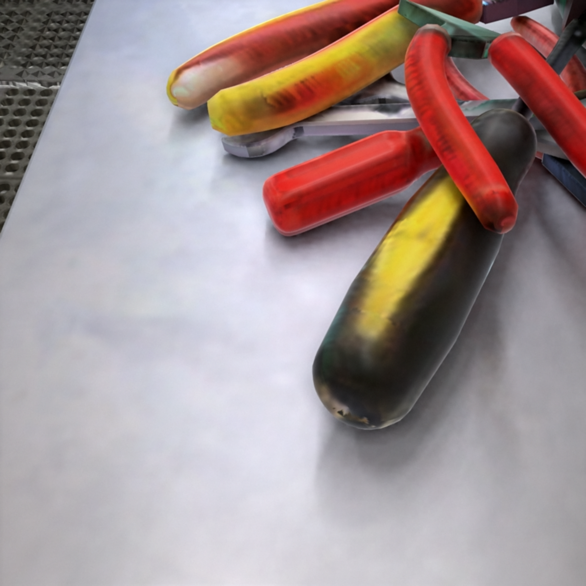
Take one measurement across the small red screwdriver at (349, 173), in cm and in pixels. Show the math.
Physical size ≈ 2.1 cm
Endpoints: (339, 148), (362, 207)
Apparent size = √((362 − 339)² + (207 − 148)²) = 63 px
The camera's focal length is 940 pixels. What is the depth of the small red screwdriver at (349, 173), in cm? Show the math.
Distance from the camera = focal length × physical size ÷ apparent size = 940 × 2.1 ÷ 63 = 31.3 cm
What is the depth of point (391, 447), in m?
0.248
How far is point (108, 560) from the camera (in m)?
0.229
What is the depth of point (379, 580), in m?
0.222
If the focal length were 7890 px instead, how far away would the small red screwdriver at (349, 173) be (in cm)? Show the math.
Distance from the camera = focal length × physical size ÷ apparent size = 7890 × 2.1 ÷ 63 = 263.0 cm
